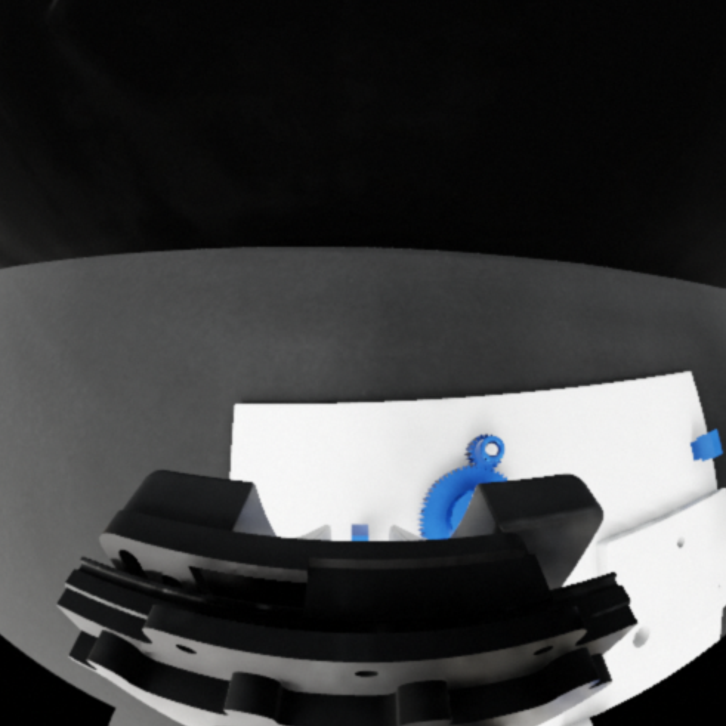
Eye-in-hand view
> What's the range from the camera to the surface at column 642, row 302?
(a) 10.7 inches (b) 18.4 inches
(a)
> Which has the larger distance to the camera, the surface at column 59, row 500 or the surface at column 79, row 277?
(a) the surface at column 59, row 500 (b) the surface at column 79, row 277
(b)
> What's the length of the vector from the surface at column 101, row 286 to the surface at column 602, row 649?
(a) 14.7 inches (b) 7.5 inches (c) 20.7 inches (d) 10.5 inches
(a)
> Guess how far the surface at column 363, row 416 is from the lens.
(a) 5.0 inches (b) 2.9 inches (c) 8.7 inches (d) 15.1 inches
(c)
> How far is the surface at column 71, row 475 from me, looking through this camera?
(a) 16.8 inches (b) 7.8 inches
(b)
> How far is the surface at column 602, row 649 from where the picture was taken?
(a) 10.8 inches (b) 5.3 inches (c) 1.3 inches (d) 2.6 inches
(c)
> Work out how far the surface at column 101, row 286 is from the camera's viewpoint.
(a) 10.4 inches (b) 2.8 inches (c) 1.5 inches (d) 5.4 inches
(a)
